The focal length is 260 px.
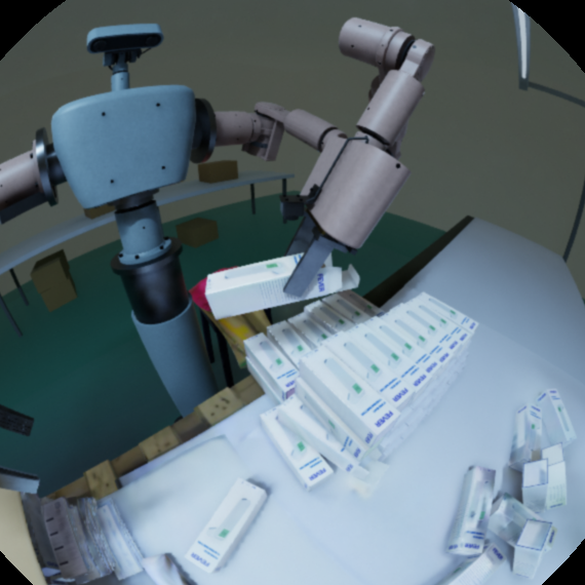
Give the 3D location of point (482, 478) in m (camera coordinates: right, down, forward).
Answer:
(0.322, 0.304, 0.270)

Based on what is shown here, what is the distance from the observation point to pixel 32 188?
0.914ft

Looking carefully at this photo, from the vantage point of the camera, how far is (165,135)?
393mm

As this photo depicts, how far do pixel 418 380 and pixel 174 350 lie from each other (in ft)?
1.867

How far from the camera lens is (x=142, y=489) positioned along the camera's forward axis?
29.5 centimetres

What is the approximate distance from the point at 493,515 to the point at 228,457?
47.2 centimetres

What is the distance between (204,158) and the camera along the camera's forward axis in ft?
1.709

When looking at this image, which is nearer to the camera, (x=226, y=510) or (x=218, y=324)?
(x=226, y=510)

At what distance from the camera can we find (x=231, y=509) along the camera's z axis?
0.871 ft

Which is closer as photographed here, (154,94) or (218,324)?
(154,94)

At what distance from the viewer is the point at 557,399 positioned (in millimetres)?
357

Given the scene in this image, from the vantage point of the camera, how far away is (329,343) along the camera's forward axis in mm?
389

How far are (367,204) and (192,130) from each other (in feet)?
1.427

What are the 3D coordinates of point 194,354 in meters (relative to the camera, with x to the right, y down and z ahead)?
(-0.273, 0.171, 0.675)

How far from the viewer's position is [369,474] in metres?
0.310

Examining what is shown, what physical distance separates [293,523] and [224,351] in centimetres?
92.5

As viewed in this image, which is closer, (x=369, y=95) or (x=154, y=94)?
(x=369, y=95)
